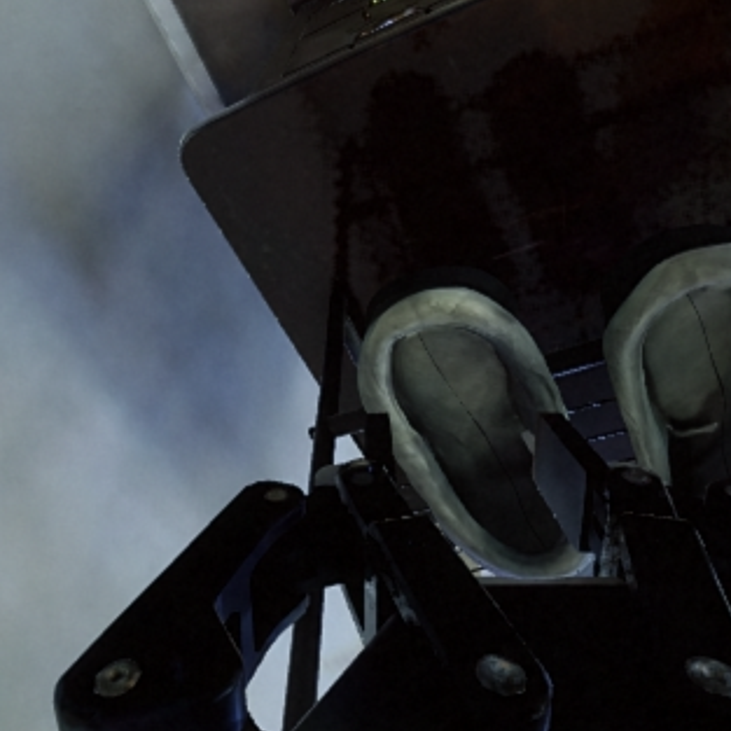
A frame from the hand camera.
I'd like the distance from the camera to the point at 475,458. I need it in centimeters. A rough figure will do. About 34 cm
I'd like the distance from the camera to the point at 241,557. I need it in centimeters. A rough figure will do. About 10 cm
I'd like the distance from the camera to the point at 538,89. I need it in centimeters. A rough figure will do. About 36 cm
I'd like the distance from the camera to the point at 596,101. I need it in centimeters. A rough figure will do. About 36 cm
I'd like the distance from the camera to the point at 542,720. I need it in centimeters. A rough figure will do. About 7 cm
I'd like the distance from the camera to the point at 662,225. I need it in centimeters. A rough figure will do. About 42 cm
